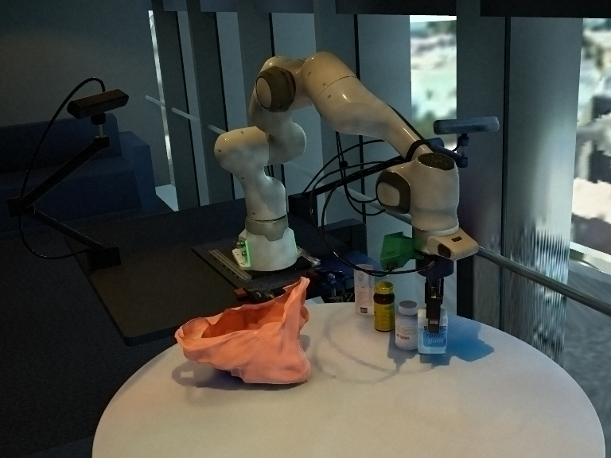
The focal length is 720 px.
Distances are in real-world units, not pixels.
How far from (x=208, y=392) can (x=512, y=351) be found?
0.637 meters

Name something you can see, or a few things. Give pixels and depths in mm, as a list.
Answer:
- yellow capped bottle (381, 316): 1607 mm
- salmon-pink plastic bag (251, 353): 1396 mm

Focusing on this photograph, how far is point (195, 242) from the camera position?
2335 mm

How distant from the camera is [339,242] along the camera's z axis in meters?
2.239

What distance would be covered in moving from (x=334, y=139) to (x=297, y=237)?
1.107 meters

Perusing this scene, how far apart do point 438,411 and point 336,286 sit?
0.661 metres

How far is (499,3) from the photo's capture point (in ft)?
7.188

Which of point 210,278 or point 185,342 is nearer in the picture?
point 185,342

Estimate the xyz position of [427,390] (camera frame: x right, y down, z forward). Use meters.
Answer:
(0.236, 0.311, 1.393)

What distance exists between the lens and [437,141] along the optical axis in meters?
2.115

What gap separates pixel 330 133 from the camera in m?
3.296

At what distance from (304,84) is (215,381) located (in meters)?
0.652

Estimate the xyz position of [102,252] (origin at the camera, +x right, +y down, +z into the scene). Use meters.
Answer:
(-0.605, 0.070, 2.147)

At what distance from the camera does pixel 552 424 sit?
1.270 metres

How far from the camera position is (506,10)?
2.168 metres

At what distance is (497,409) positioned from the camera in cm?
132.1

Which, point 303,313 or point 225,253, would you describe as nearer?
point 303,313

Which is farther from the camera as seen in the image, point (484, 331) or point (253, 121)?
point (253, 121)
